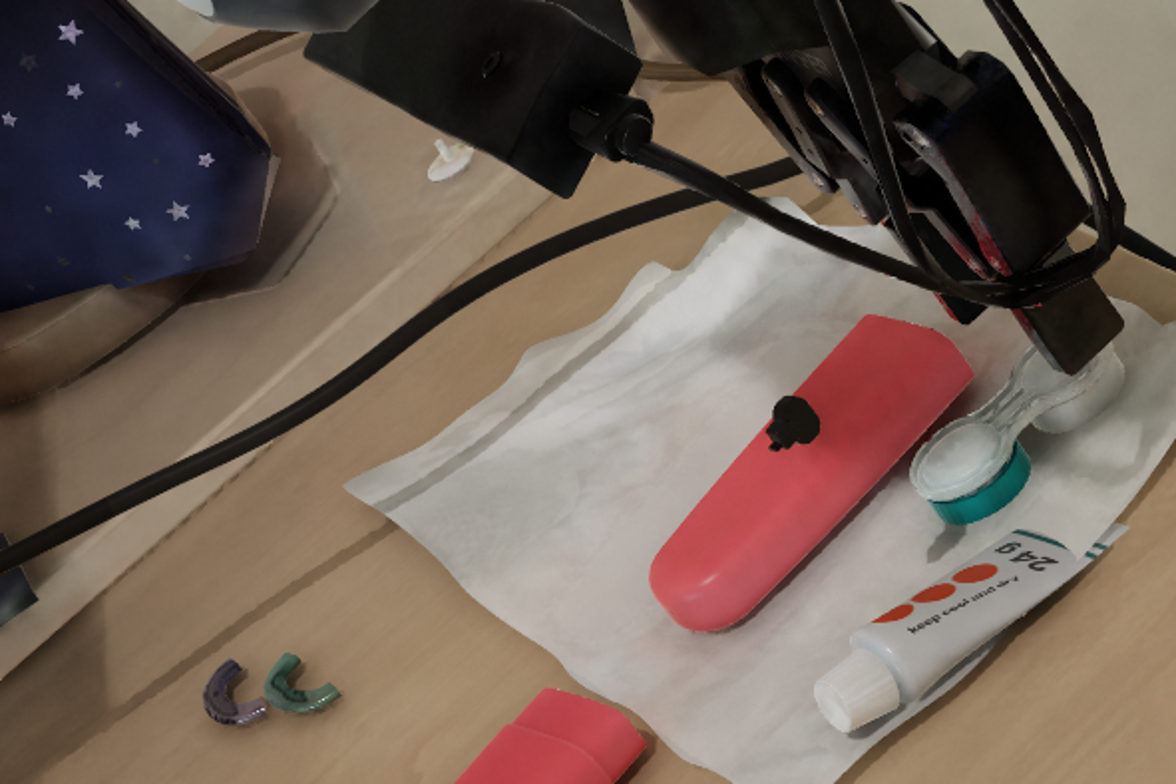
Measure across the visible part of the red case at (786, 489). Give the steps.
Physical span ~ 10.8 cm
Opposite edges: (670, 616), (934, 330)
Span in pixels = sqrt((934 - 670)**2 + (616 - 330)**2) = 389 px
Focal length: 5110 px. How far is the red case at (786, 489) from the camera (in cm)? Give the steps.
Depth = focal length * physical span / span in pixels = 5110 * 10.8 / 389 = 141.9 cm
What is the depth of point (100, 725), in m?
1.53
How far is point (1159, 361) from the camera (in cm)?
137.3
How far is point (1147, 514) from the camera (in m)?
1.33
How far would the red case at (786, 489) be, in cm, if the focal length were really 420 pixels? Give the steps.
Depth = focal length * physical span / span in pixels = 420 * 10.8 / 389 = 11.7 cm
